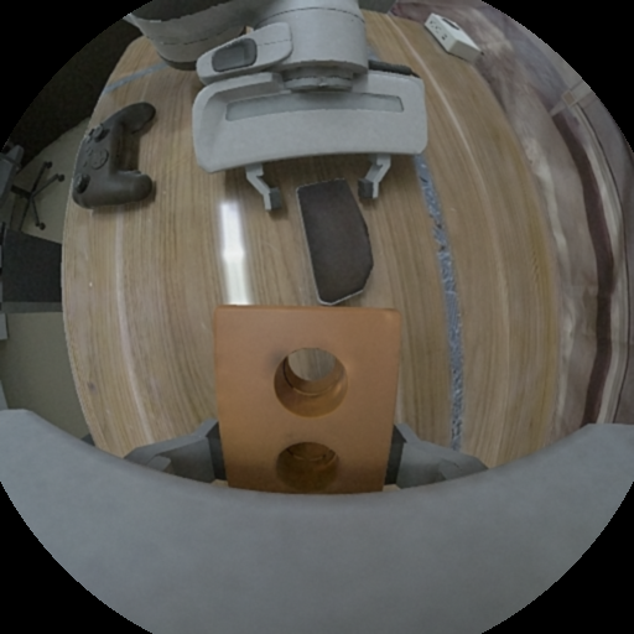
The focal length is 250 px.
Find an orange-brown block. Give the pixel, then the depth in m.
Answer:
(346, 429), 0.065 m

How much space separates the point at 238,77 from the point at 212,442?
209 millimetres

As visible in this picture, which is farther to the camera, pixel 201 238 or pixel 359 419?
pixel 201 238

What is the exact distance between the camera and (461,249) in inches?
9.58

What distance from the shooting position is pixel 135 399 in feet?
0.68

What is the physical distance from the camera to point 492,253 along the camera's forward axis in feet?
0.82

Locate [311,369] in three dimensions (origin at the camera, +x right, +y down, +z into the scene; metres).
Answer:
(-0.005, 0.050, 0.228)

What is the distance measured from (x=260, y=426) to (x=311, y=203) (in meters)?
0.19

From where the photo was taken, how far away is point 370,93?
5.28 inches

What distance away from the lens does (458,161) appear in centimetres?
24.1

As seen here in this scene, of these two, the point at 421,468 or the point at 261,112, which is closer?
the point at 421,468

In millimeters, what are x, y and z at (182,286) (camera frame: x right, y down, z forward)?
(-129, -29, 212)

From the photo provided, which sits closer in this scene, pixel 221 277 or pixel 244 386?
pixel 244 386

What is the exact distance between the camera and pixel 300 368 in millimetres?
227

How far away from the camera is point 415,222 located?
236 millimetres

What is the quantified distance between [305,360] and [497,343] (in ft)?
0.79

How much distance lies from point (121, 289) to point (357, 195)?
267 millimetres

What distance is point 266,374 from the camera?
6.5 centimetres

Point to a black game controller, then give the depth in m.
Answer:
(118,187), 0.164 m
